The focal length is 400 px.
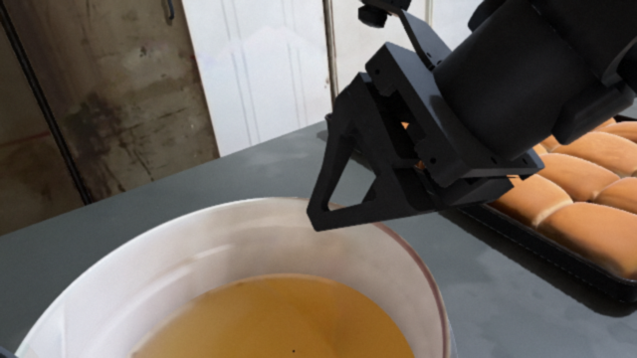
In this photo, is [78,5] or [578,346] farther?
[78,5]

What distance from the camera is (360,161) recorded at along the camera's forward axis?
69.0 centimetres

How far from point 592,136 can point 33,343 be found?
2.175 ft

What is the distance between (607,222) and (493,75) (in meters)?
0.35

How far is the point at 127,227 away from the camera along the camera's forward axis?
0.58 metres

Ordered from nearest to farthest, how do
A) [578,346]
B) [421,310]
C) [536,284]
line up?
[421,310]
[578,346]
[536,284]

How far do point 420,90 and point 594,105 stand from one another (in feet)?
0.20

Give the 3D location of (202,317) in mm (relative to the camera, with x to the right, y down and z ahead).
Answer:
(-71, 85, 244)

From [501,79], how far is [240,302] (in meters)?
0.19

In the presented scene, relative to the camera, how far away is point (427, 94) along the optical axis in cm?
16.0

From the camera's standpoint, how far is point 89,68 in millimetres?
1123

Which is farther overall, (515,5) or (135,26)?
(135,26)

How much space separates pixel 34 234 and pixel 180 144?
32.06 inches

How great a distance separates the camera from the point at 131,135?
1257 millimetres

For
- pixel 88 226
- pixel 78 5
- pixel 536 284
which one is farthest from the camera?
pixel 78 5

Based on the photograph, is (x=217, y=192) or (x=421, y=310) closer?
(x=421, y=310)

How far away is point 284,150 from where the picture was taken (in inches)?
30.04

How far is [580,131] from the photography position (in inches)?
6.11

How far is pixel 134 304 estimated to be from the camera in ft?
0.74

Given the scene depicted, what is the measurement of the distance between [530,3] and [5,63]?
1257 millimetres

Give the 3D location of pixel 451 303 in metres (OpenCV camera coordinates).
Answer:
(0.132, 0.124, 0.397)

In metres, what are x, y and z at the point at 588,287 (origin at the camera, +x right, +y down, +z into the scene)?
(0.269, 0.108, 0.397)

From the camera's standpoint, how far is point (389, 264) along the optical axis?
0.21 m
